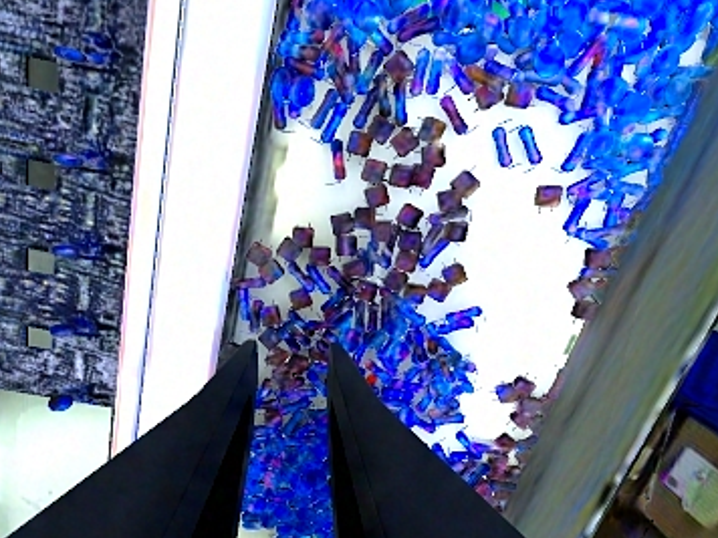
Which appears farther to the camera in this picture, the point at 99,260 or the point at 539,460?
the point at 539,460

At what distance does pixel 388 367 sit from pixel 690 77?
0.179m

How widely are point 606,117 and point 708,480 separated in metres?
1.087

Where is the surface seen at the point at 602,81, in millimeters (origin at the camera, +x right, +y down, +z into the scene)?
(98, -79, 190)

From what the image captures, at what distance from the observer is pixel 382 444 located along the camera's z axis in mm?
63

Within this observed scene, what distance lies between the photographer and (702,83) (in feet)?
0.631

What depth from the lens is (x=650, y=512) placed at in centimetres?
108.1

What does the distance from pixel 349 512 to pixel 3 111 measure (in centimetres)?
21.0

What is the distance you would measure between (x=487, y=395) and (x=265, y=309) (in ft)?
0.430

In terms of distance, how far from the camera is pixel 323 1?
0.500 feet

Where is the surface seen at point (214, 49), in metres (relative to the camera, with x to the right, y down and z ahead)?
(-0.062, -0.090, 0.154)

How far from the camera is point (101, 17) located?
0.150 m

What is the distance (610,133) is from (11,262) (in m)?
0.283

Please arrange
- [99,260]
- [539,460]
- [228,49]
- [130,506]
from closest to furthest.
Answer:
[130,506]
[228,49]
[99,260]
[539,460]

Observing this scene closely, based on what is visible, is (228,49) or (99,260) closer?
(228,49)

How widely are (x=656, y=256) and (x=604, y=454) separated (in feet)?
0.297

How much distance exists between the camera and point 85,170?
6.47 inches

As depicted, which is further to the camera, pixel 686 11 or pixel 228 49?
pixel 686 11

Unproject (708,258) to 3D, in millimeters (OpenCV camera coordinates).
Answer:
(128, -3, 175)

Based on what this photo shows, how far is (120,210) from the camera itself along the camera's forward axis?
0.172 m

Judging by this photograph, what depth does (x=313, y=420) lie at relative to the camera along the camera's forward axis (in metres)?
0.210

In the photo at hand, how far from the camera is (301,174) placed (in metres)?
0.176

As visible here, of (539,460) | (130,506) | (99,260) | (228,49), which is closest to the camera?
(130,506)
